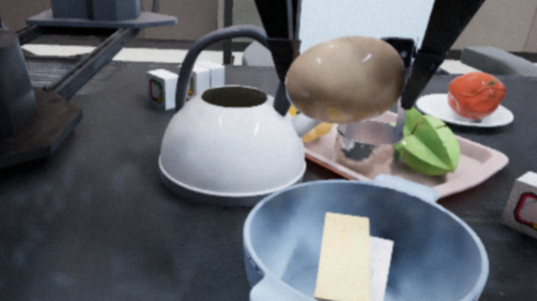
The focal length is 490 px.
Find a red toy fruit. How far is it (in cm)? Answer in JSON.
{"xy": [490, 93], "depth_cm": 50.4}
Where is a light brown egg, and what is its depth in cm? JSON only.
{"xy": [331, 70], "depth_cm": 22.0}
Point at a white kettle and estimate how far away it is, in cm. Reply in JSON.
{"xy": [235, 154], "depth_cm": 35.4}
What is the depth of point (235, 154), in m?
0.354
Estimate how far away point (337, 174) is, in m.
0.422
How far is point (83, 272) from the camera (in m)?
0.302
